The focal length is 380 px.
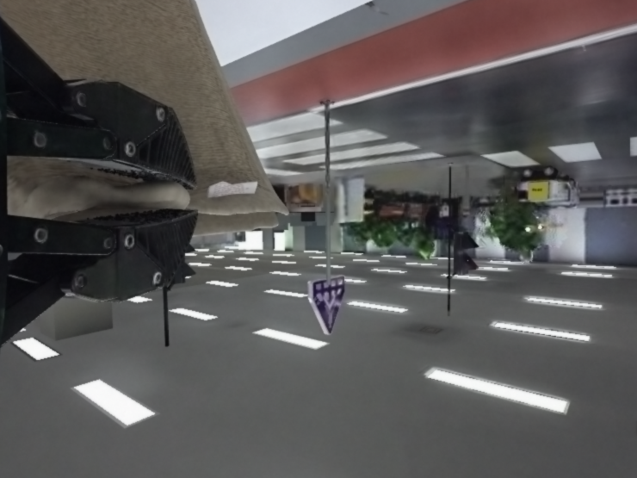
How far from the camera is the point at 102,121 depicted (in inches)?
4.48

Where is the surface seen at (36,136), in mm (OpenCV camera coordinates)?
(-66, -24, 90)

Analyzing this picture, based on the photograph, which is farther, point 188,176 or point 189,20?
point 189,20

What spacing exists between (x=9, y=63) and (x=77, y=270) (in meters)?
0.053

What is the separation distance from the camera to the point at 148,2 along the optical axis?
0.861 ft

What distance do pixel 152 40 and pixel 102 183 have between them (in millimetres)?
157

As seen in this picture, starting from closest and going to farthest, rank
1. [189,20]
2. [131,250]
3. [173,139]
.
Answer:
[131,250]
[173,139]
[189,20]

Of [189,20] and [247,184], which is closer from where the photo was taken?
[247,184]

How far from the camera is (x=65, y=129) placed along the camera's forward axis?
0.328ft

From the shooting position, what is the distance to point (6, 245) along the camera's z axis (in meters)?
0.070

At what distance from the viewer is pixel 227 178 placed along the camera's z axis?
23.8 cm

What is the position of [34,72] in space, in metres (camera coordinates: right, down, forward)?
(-0.070, -0.041, 0.094)

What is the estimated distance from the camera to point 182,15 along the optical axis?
0.278m

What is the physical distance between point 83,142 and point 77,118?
1.0cm

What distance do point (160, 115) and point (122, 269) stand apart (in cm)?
5.9

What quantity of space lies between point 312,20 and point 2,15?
1.131 ft

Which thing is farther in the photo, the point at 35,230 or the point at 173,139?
the point at 173,139

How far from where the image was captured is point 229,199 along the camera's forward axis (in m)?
0.225

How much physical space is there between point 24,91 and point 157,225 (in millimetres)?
62

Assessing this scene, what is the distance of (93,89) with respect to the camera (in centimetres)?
10.9

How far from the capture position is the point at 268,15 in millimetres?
444

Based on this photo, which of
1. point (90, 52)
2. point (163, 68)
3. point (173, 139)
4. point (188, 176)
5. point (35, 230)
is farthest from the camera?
point (163, 68)

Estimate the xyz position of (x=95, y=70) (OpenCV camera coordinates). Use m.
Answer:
(-0.125, -0.094, 0.213)
